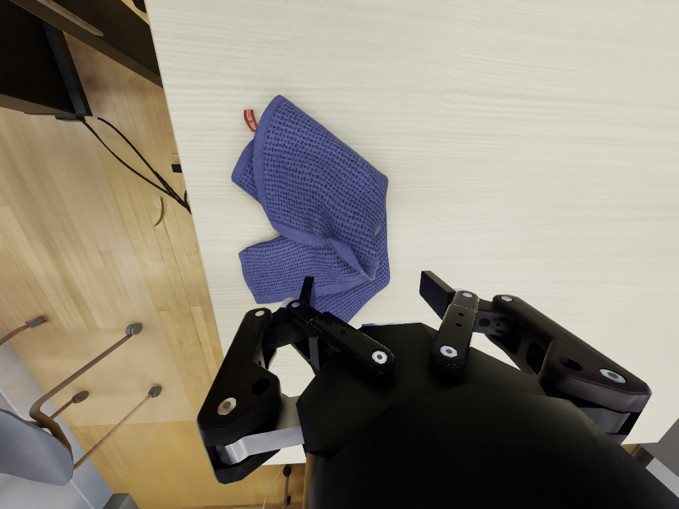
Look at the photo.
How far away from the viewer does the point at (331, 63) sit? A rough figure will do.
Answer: 19 cm
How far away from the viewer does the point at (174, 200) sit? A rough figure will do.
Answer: 89 cm
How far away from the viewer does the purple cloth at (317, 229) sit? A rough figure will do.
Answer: 19 cm
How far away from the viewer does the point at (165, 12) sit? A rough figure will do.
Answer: 18 cm
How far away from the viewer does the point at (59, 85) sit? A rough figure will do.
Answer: 62 cm
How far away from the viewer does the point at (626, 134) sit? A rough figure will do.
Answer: 23 cm
